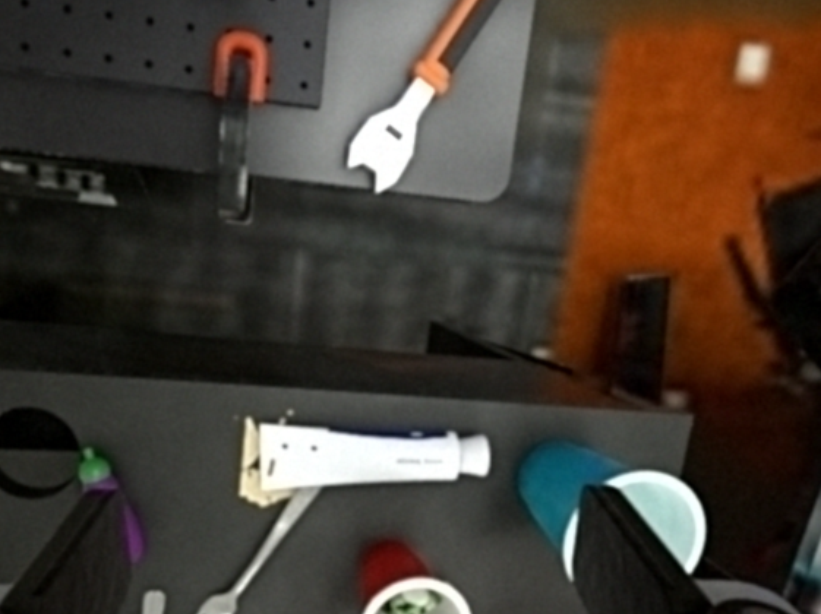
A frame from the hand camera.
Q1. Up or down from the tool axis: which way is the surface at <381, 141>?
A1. Up.

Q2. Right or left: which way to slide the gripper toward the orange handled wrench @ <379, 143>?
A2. Right.

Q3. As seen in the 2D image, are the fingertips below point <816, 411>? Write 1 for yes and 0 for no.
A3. 1.

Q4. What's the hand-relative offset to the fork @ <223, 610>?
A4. Left: 10.1 cm; down: 28.0 cm; forward: 32.4 cm.

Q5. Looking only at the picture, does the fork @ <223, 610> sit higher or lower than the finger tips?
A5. Lower.

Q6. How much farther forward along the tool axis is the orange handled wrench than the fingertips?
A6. 36.7 cm.

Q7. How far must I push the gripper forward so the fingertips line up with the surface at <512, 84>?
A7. 39.6 cm.

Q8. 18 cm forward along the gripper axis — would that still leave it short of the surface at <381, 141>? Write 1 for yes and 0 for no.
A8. 1

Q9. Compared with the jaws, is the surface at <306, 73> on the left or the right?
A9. Left.

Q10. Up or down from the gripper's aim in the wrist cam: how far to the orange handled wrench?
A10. Up: 7.4 cm.

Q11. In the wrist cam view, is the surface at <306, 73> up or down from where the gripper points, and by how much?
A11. Up: 11.7 cm.

